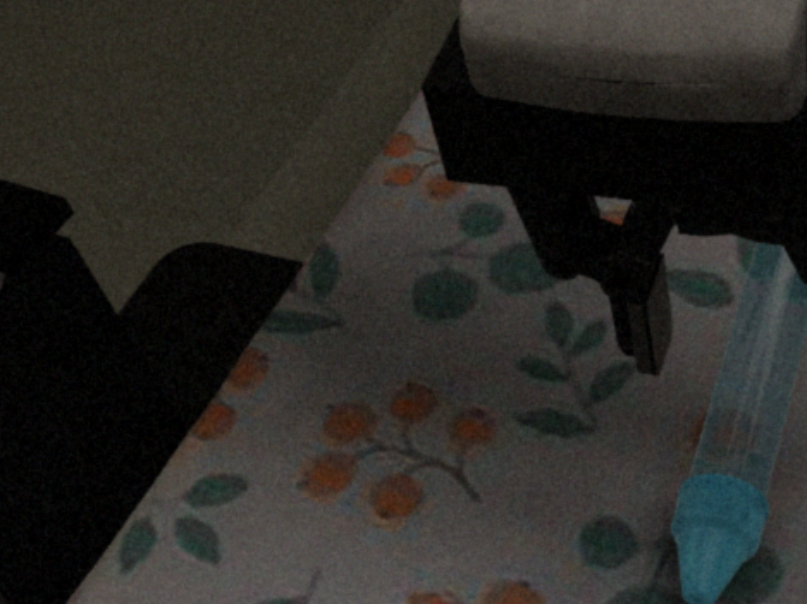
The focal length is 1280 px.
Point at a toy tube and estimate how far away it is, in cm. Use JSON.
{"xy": [701, 523], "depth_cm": 44.2}
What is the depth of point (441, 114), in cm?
26.1
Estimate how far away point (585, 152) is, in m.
0.258
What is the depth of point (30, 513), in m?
0.646
